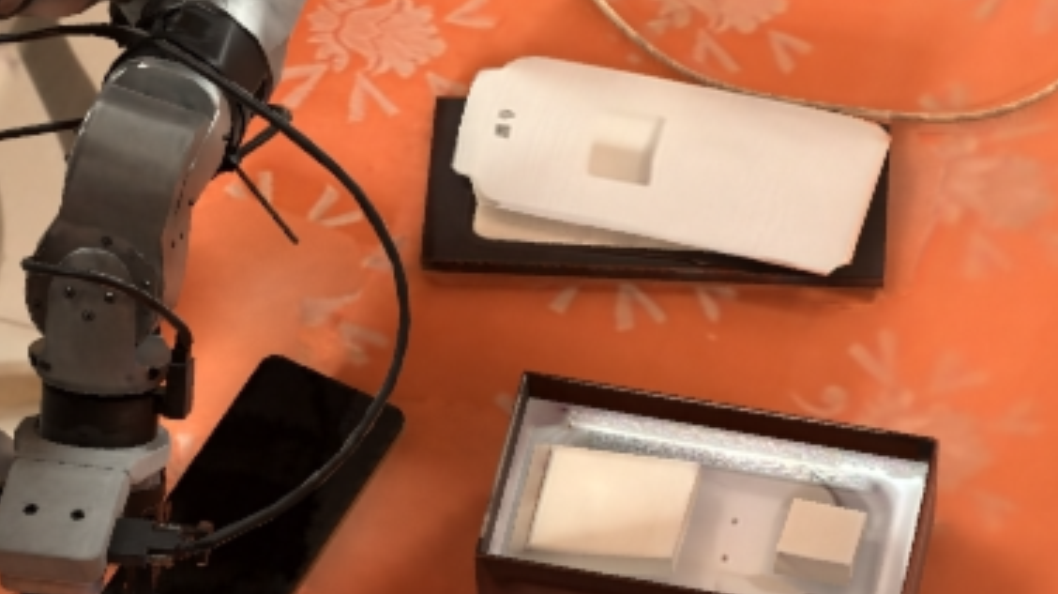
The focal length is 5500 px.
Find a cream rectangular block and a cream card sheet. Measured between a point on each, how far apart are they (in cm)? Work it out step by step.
Cream rectangular block: at (572, 513), depth ~ 233.4 cm
Cream card sheet: at (499, 218), depth ~ 246.0 cm
Offset across the image ~ 13.4 cm
Depth offset = 246.0 - 233.4 = 12.6 cm
Straight-line distance = sqrt(offset across the image**2 + depth offset**2) = sqrt(13.4**2 + 12.6**2) = 18.4 cm
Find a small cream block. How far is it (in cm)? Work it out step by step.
Location: (814, 541)
Edges: (782, 535), (858, 550)
Apparent span = sqrt((858 - 782)**2 + (550 - 535)**2) = 77 px
True span ~ 3.3 cm
Distance = focal length * true span / apparent span = 5500 * 3.3 / 77 = 235.7 cm
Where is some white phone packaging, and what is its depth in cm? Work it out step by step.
Location: (572, 130)
Edges: (461, 118), (869, 201)
Apparent span = sqrt((869 - 461)**2 + (201 - 118)**2) = 416 px
True span ~ 18.8 cm
Distance = focal length * true span / apparent span = 5500 * 18.8 / 416 = 248.6 cm
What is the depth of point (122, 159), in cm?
221.4
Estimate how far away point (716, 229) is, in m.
2.447
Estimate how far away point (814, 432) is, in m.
2.346
